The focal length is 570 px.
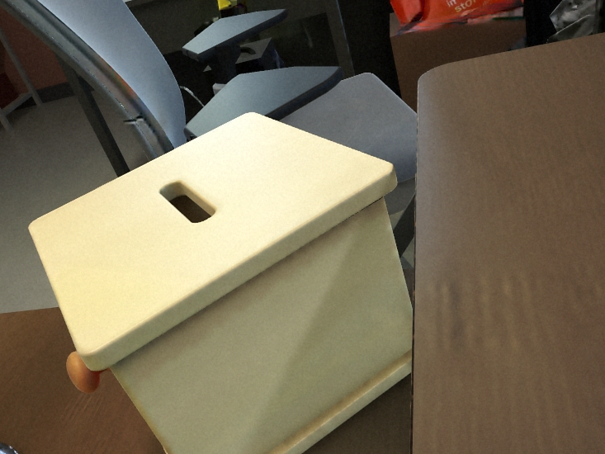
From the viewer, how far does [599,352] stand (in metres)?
0.12

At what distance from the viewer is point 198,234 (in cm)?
25.0

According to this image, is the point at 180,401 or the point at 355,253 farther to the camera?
the point at 355,253

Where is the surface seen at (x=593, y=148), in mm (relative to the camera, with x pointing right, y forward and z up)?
(97, 192, 26)

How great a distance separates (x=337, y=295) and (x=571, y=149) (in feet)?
0.38

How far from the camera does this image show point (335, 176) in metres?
0.26

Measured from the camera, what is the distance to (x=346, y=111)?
113.4 centimetres

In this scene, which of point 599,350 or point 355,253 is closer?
point 599,350

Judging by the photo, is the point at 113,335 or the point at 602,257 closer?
the point at 602,257

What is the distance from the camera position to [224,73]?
110.2 centimetres

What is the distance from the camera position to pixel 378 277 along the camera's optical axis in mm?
272

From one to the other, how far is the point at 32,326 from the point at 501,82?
0.37 metres

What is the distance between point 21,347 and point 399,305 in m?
0.29

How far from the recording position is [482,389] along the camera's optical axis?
12.6 cm

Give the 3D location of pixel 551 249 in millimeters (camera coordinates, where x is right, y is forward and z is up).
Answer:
(68, 156, -6)

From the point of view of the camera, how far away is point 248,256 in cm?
22.4

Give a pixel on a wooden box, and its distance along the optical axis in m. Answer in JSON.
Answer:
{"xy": [223, 300], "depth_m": 0.231}

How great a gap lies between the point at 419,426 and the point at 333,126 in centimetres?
99.4
